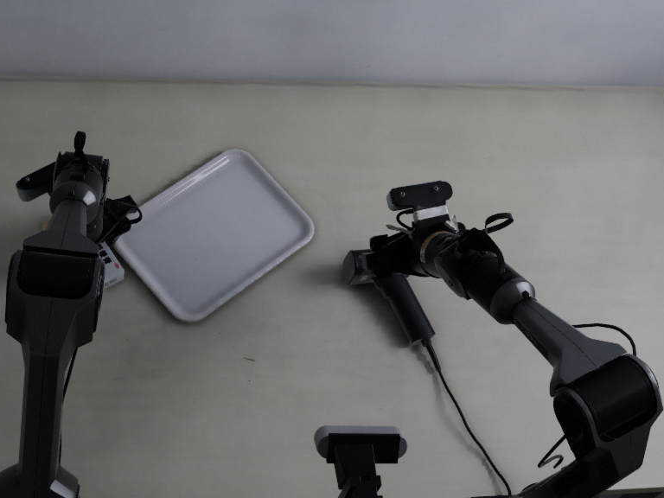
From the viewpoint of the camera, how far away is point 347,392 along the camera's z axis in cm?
164.2

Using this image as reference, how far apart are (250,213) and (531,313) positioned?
24.04 inches

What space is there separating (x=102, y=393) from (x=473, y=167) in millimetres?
687

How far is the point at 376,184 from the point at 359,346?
27.8 centimetres

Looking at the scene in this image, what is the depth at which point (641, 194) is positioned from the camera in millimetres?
1884

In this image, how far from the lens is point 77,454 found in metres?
1.542

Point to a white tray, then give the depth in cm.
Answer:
(209, 263), 170.0 cm

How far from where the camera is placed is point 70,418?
156.3 centimetres

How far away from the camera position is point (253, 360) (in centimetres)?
164.3

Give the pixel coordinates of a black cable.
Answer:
(438, 367)

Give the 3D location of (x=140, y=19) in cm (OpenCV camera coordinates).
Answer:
(-28.2, -33.8, 171.3)

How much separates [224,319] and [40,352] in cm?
48.7

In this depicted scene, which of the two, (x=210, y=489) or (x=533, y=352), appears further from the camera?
(x=533, y=352)

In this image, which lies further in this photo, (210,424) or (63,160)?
(210,424)

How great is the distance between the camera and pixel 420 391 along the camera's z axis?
65.39 inches

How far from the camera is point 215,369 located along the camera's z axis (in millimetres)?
1628

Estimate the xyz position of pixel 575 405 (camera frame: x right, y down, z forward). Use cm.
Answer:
(24.4, 15.7, 115.9)

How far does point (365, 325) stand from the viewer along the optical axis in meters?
1.696

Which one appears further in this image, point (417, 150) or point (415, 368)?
point (417, 150)
